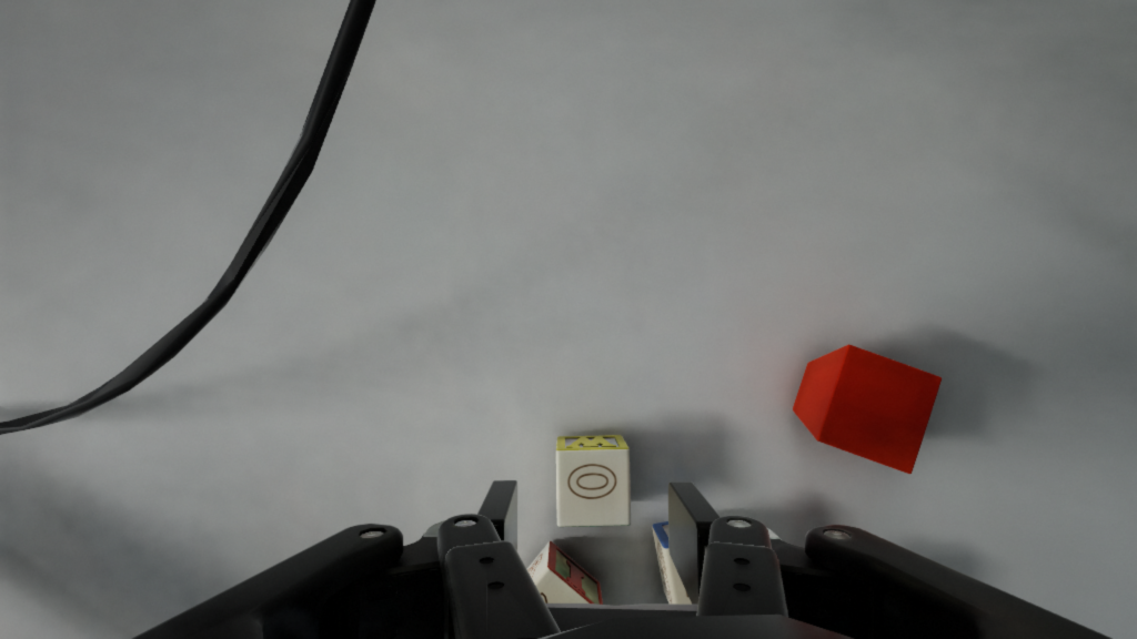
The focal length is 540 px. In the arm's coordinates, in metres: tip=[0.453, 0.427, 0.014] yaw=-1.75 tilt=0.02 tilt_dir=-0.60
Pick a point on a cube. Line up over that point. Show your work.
Cube: at (583, 463)
Spot straight below the gripper: (585, 474)
Offset right in the picture ≈ -0.001 m
Offset up in the picture ≈ 0.005 m
Picture right, in the arm's axes = (cos(yaw), sin(yaw)) = (cos(-1.75), sin(-1.75)) = (-0.178, -0.984)
Picture up, in the arm's axes = (-sin(yaw), cos(yaw)) = (0.984, -0.178)
Move = offset right · picture right + offset up · picture up = -0.001 · (-0.178, -0.984) + 0.005 · (0.984, -0.178) = (0.005, 0.000) m
New position = tip + move = (0.453, 0.427) + (0.005, 0.000) = (0.458, 0.427) m
Distance to move = √(0.005² + 0.000²) = 0.005 m
Lined up already (within 0.02 m)? 0.005 < 0.02, so yes
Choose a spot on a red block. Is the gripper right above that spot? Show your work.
Red block: at (863, 409)
Spot straight below the gripper: (585, 474)
Offset right in the picture ≈ 0.110 m
Offset up in the picture ≈ 0.026 m
Picture right, in the arm's axes = (cos(yaw), sin(yaw)) = (cos(-1.75), sin(-1.75)) = (-0.178, -0.984)
Picture up, in the arm's axes = (-sin(yaw), cos(yaw)) = (0.984, -0.178)
Move = offset right · picture right + offset up · picture up = 0.110 · (-0.178, -0.984) + 0.026 · (0.984, -0.178) = (0.006, -0.113) m
New position = tip + move = (0.453, 0.427) + (0.006, -0.113) = (0.459, 0.314) m
Distance to move = √(0.006² + (-0.113)²) = 0.113 m
Lined up (within 0.02 m)? 0.113 ≥ 0.02, so no
